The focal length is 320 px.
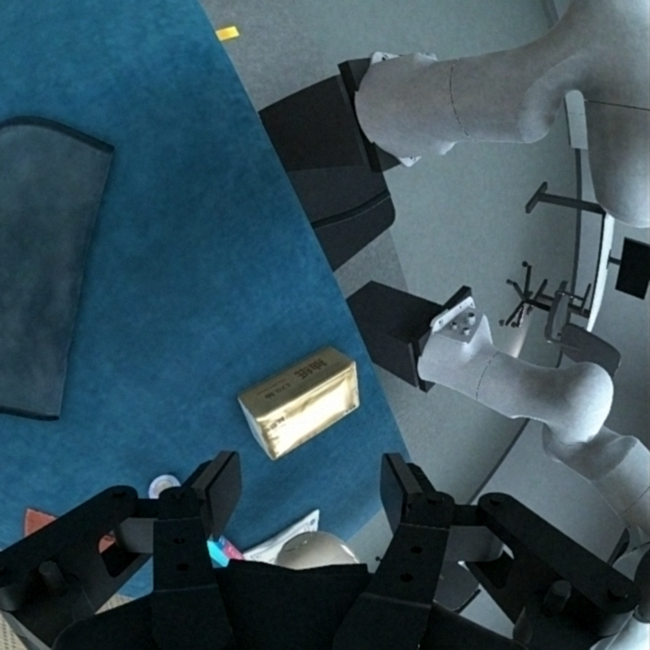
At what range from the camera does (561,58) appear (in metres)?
0.154

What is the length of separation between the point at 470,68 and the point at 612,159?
171 mm

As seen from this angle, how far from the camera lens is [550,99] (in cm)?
20.2

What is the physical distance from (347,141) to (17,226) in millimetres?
428

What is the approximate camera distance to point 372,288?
2.724 feet

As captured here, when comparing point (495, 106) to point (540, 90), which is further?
point (495, 106)

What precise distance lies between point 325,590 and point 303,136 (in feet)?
1.879

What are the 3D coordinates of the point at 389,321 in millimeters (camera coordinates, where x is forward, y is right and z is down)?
(708, 144, -8)

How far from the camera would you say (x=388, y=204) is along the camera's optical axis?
3.625 feet

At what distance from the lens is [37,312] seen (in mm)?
228

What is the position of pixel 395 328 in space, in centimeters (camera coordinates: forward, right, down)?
(68.3, 15.2, 0.8)

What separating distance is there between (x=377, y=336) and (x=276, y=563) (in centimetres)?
50.7

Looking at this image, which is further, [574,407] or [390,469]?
[574,407]

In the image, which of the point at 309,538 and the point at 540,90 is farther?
the point at 309,538

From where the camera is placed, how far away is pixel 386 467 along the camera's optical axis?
0.114 meters

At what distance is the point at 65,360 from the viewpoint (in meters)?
0.260

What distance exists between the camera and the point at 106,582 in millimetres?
52
